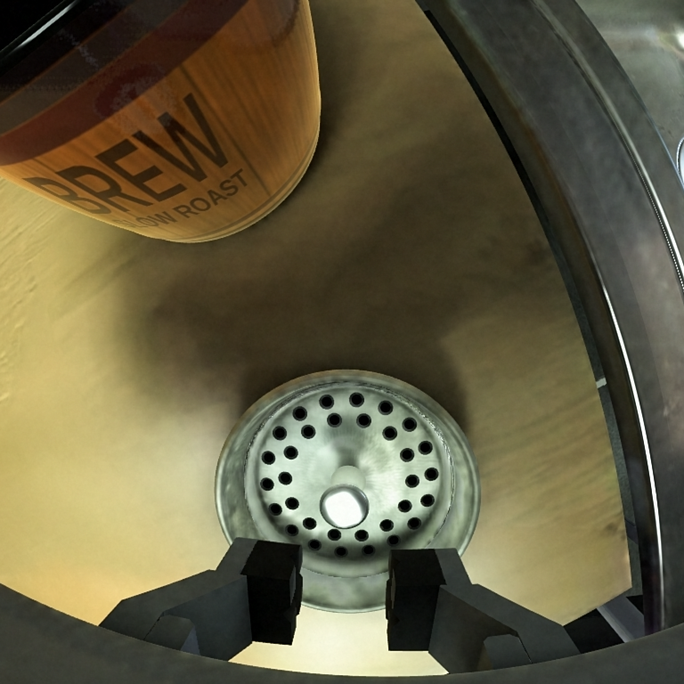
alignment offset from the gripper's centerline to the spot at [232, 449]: left 1.4 inches, up 0.8 inches
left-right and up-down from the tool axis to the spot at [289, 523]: left 0.9 inches, down 0.6 inches
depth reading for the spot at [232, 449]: 4.5 inches
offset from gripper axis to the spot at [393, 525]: right 0.6 inches, down 0.6 inches
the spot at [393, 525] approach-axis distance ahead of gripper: 2.0 inches
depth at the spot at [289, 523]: 5.4 inches
